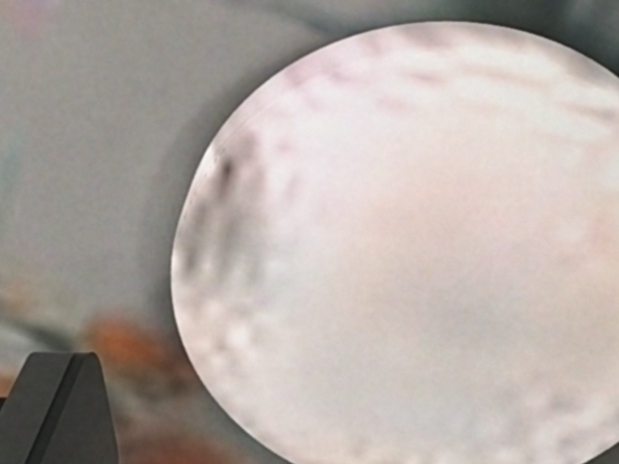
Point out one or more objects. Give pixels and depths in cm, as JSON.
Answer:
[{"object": "white round lid", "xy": [357, 295], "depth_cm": 14.6}]

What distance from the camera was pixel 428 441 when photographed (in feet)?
0.521

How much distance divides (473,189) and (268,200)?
27 mm

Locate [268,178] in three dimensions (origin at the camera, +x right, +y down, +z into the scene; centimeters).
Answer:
(-0.5, -0.7, 13.7)

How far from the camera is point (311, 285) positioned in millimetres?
145

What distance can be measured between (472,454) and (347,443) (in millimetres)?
19

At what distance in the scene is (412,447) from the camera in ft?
0.524

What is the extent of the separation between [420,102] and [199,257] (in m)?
0.037

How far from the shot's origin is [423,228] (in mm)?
139

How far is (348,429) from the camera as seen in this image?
6.25 inches

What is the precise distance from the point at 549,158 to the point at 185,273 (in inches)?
2.03

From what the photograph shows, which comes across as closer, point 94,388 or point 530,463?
point 94,388

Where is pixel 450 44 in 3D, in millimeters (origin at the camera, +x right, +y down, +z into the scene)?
(17, -23, 128)

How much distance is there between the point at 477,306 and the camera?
0.477 feet

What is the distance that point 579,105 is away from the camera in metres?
0.129

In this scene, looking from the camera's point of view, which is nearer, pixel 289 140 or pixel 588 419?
pixel 289 140

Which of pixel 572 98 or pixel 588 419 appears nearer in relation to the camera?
pixel 572 98

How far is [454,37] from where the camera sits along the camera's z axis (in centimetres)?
13.0
